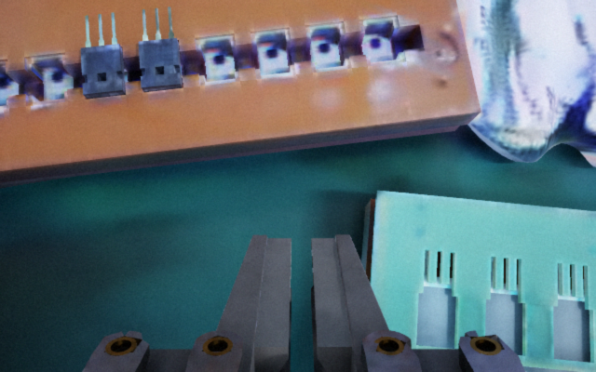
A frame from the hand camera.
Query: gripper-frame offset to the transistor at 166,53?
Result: The fingertips will meet the transistor at 166,53 after a gripper-frame move of 0.056m to the left, 0.060m up and 0.076m forward.
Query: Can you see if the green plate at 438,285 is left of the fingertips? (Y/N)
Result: N.
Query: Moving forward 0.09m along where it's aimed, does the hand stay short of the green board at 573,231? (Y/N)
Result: N.
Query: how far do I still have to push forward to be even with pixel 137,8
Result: 0.090m in the pointing direction.
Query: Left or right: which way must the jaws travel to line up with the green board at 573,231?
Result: Easy: right.
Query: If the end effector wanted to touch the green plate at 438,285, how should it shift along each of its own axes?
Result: Measured from the fingertips in the gripper's own frame, the green plate at 438,285 lies 0.059m to the right, 0.035m down and 0.050m forward.
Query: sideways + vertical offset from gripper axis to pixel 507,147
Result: In the gripper frame, pointing the fingers straight at pixel 507,147 calls for a shift of 0.098m to the right and 0.014m up.
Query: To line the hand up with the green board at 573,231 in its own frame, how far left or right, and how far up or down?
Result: The in-plane displacement from the gripper axis to the green board at 573,231 amounts to 0.118m to the right and 0.014m down.
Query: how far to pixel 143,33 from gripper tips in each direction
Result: 0.066m to the left, 0.067m up and 0.084m forward, relative to the hand.
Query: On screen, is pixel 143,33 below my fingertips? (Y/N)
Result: N.
